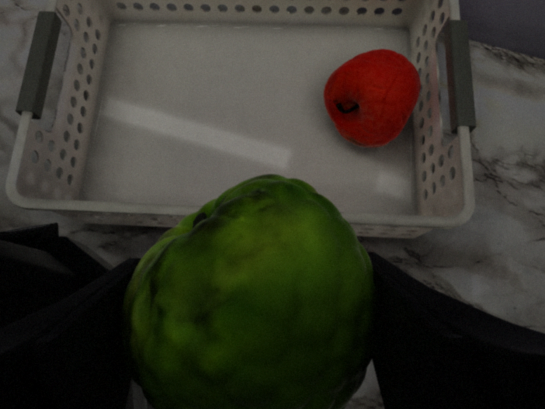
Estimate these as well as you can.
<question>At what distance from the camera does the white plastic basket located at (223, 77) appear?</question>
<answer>0.382 meters.</answer>
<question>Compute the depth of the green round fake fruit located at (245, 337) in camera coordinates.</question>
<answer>0.097 meters.</answer>
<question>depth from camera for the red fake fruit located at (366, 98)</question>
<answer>0.303 meters.</answer>
